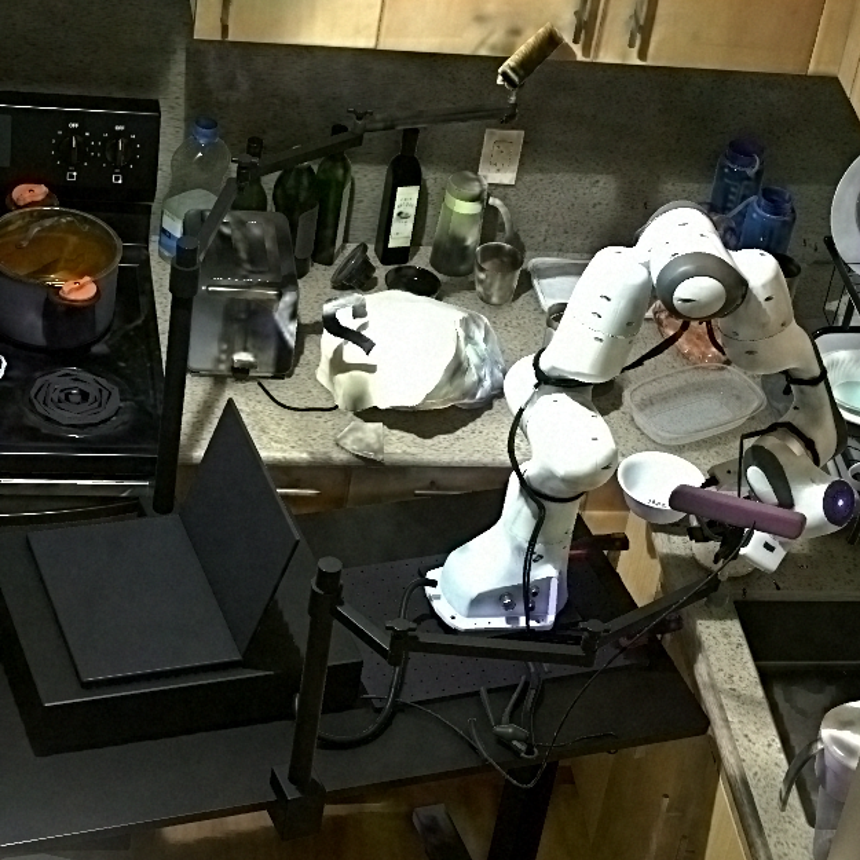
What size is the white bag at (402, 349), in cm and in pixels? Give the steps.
True size ≈ 31.2 cm
Edges: (320, 351), (503, 347)
Apparent size = √((503 - 320)² + (351 - 347)²) = 183 px
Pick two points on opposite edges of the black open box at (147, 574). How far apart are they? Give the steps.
True size ≈ 38.1 cm
Edges: (55, 619), (286, 508)
Apparent size = √((286 - 55)² + (619 - 508)²) = 256 px
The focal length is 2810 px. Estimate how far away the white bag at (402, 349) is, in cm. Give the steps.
Distance from the camera = focal length · true size / apparent size = 2810 · 31.2 / 183 = 479.1 cm
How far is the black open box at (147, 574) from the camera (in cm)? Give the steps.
Distance from the camera = focal length · true size / apparent size = 2810 · 38.1 / 256 = 418.2 cm
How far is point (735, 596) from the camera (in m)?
4.508
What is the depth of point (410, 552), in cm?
446.2
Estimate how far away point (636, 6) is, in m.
4.499
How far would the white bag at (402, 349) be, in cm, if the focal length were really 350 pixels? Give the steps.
Distance from the camera = focal length · true size / apparent size = 350 · 31.2 / 183 = 59.7 cm
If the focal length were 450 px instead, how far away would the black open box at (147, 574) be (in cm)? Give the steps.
Distance from the camera = focal length · true size / apparent size = 450 · 38.1 / 256 = 67.0 cm
